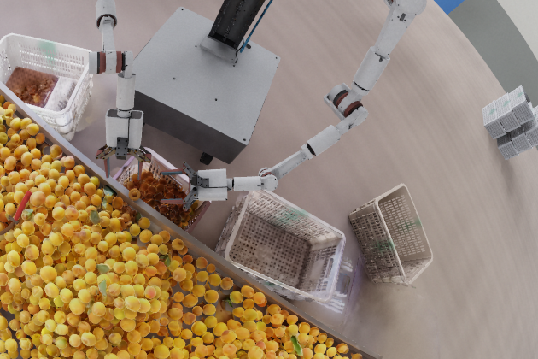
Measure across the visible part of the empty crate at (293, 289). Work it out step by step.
Actual size ≈ 56.2 cm
Opposite edges: (228, 217), (337, 278)
Size in the image = √((337 − 228)² + (278 − 217)²) = 125 px
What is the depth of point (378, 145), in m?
2.06
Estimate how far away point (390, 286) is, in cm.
169.0
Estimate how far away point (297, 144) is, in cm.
175.3
